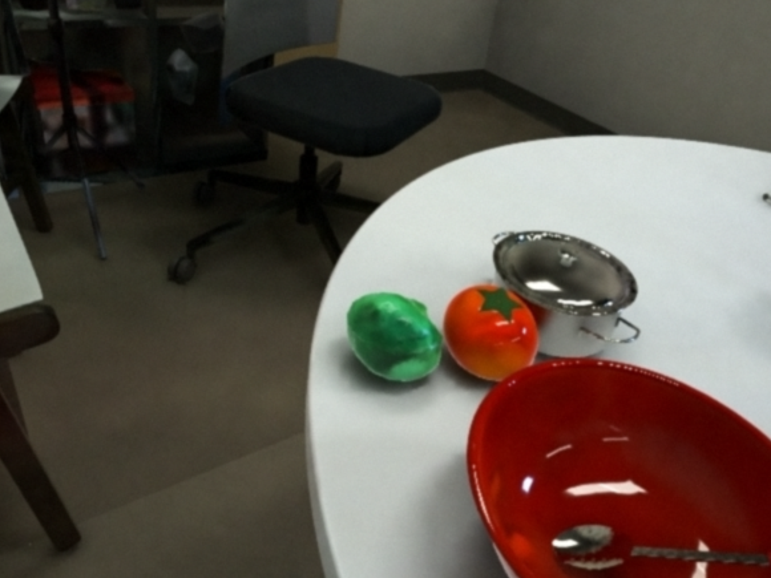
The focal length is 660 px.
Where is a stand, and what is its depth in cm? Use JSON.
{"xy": [68, 117], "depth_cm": 167.2}
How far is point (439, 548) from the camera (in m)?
0.310
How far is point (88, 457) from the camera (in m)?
1.179
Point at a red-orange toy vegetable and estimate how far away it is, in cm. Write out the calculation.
Pixel: (473, 336)
Edges: (450, 352), (528, 310)
Apparent size = sqrt((528 - 450)^2 + (352 - 310)^2) = 89 px
Real size: about 5.5 cm
Depth = focal length * real size / apparent size = 660 * 5.5 / 89 = 40.8 cm
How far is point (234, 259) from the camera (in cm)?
176.5
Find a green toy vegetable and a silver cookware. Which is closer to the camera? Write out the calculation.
Green toy vegetable: at (379, 332), depth: about 38.0 cm
Silver cookware: at (550, 275), depth: about 44.1 cm
Comparison: 38.0 < 44.1
Answer: green toy vegetable
